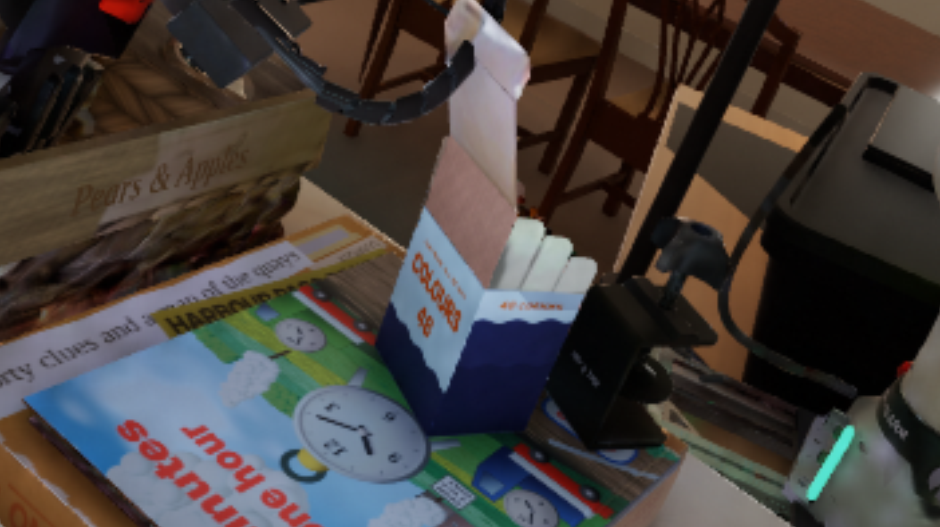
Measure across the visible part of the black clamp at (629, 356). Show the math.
Actual size ~ 12.4 cm
Edge pixels: (584, 446), (699, 222)
Apparent size = sqrt((699 - 584)**2 + (446 - 222)**2) = 252 px
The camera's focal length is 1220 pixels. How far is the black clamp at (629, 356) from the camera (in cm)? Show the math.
Distance = focal length * actual size / apparent size = 1220 * 12.4 / 252 = 60.0 cm
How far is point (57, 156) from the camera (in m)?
0.552
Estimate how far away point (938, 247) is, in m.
1.223
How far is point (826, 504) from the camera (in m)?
1.043
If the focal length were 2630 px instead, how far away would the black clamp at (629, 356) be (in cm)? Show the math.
Distance = focal length * actual size / apparent size = 2630 * 12.4 / 252 = 129.4 cm
